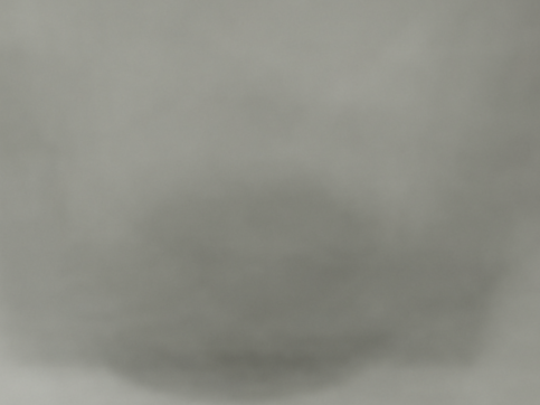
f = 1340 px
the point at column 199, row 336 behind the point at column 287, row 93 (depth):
1 in
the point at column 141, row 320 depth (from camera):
4 in
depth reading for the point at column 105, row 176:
4 in
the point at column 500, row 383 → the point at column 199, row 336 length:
1 in
